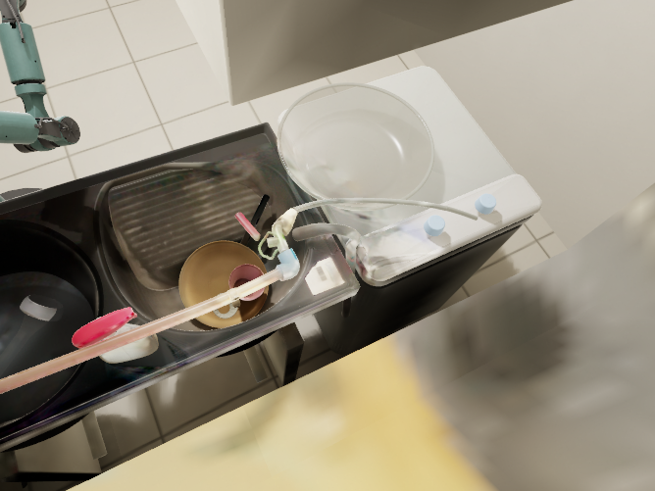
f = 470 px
> Which is closer to the camera if you compare the surface at [428, 185] and the wall pipe at [209, 307]?
a) the surface at [428, 185]
b) the wall pipe at [209, 307]
b
> With the hose at [374, 200] as zero, what's the depth of the clear plastic bowl at [381, 148]?
a) 0.3m
b) 0.2m
a
> What distance separates the surface at [63, 143] from the camera?
a) 1.0m
b) 0.6m
c) 0.3m
d) 1.7m
a
> How far off is the surface at [14, 0] from whoever took this picture?
a) 0.5m
b) 0.3m
c) 1.8m
d) 0.9m
d
> Which is closer to the camera if you compare the surface at [161, 227] and the surface at [351, 338]?
a) the surface at [161, 227]
b) the surface at [351, 338]
a
> Between the surface at [447, 292] and the surface at [101, 187], which is further from where the shot was taken?
a) the surface at [101, 187]
b) the surface at [447, 292]
b
> Can you measure the surface at [447, 292] to the clear plastic bowl at [381, 148]?
a) 1.2m
b) 3.9m
c) 2.2m
d) 0.7m
d
> Find the real distance, not the image one, between the surface at [14, 0] and the hose at [374, 200].
a) 0.4m
b) 0.2m
c) 0.9m
c
